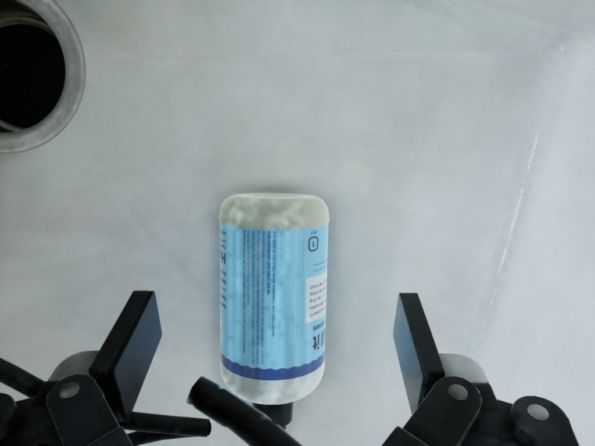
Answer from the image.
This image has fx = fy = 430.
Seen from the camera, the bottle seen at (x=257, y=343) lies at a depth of 24.1cm.
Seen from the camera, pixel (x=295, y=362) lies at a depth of 24.5cm.
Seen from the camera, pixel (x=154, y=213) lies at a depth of 29.1cm.
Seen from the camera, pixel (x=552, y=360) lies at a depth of 24.5cm.
